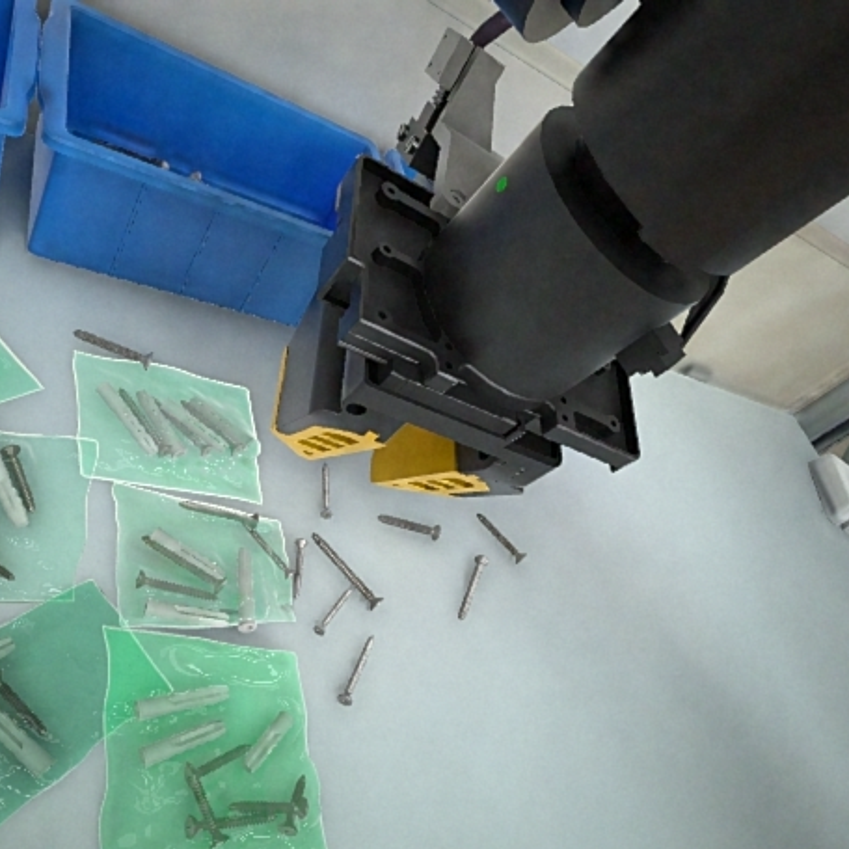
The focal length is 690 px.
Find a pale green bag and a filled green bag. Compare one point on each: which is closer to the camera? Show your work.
Pale green bag: at (187, 561), depth: about 22.0 cm
Filled green bag: at (235, 727), depth: about 19.9 cm
Depths: 19.9 < 22.0
Answer: filled green bag
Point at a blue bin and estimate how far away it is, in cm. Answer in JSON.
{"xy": [224, 254], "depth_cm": 28.3}
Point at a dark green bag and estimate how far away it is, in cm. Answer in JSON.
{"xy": [34, 730], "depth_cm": 17.5}
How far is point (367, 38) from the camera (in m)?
0.315
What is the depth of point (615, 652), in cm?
32.5
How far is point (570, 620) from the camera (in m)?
0.320
